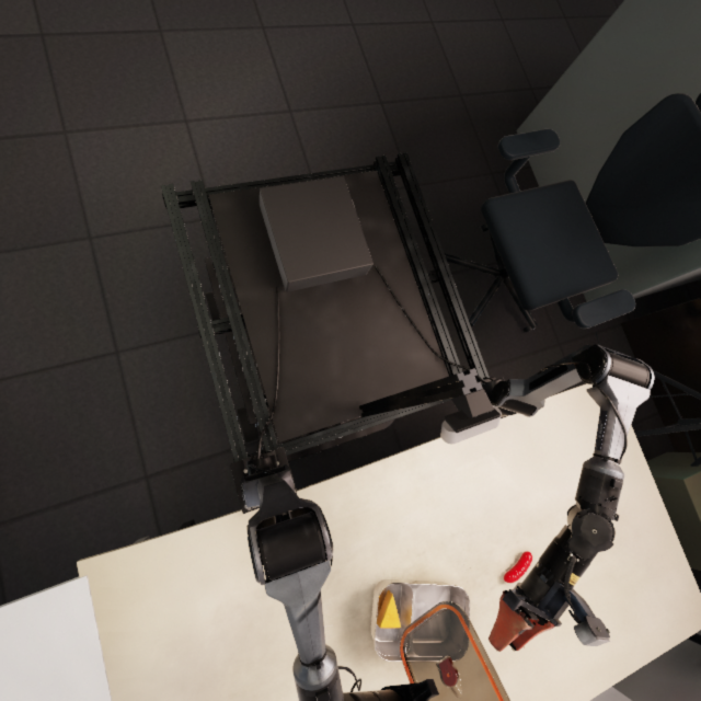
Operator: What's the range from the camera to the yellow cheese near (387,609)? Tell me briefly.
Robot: Estimated at 897 mm.
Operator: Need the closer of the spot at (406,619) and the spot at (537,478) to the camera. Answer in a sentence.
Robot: The spot at (406,619) is in front.
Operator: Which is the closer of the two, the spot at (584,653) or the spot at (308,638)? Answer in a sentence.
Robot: It's the spot at (308,638).
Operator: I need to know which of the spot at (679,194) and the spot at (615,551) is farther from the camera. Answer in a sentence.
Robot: The spot at (679,194) is the farther one.
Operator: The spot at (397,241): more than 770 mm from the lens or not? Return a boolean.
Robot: True
